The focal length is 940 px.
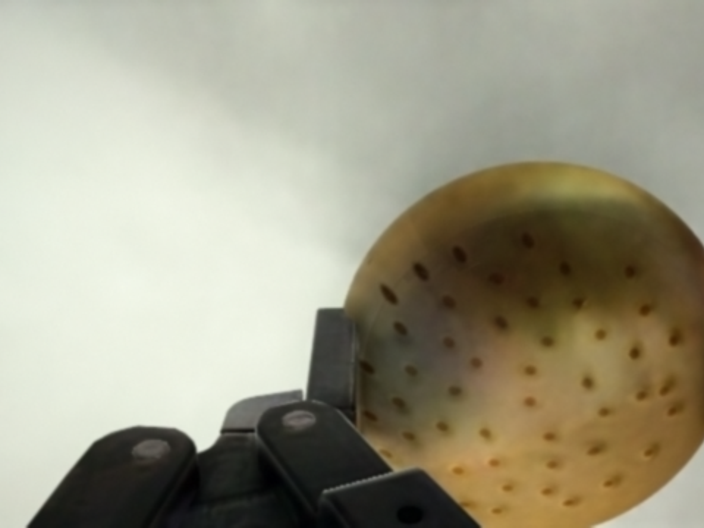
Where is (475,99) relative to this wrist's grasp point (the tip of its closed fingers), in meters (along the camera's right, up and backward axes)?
(-0.006, 0.049, -0.026)

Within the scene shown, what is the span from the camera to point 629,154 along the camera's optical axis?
20.1 cm

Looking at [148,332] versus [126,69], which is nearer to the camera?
[126,69]

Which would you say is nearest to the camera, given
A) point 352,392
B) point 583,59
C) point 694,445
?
point 352,392

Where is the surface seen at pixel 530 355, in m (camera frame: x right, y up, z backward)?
(0.028, -0.014, -0.147)

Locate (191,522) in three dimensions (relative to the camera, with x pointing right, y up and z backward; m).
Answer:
(-0.019, -0.031, -0.114)

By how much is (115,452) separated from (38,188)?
105 mm

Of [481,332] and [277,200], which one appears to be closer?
[481,332]

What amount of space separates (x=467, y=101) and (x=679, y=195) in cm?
5.1

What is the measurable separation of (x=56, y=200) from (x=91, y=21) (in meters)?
0.039

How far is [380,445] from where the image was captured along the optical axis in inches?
6.29

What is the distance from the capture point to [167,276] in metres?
0.210

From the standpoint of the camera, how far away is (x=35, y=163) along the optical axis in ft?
0.662

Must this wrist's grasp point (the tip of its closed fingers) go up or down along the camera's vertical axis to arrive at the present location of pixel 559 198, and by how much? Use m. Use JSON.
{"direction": "up", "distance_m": 0.025}

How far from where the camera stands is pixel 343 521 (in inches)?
3.69

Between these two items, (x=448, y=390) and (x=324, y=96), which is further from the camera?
(x=324, y=96)

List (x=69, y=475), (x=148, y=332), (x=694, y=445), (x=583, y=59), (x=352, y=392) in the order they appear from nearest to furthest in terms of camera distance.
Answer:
(x=69, y=475) < (x=352, y=392) < (x=694, y=445) < (x=583, y=59) < (x=148, y=332)

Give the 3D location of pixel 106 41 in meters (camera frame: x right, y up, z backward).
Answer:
(-0.050, 0.045, -0.193)

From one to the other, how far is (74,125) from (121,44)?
0.066ft

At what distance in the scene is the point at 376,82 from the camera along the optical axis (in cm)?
19.6

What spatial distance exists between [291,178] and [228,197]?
1.4cm

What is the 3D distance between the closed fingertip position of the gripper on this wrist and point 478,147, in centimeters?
4.9

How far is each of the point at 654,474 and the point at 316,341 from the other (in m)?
0.062

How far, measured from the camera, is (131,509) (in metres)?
0.103

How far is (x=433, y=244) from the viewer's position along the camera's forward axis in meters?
0.148

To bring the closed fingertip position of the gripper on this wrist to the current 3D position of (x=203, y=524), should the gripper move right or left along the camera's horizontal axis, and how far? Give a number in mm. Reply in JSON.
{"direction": "left", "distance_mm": 50}

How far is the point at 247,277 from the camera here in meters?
0.211
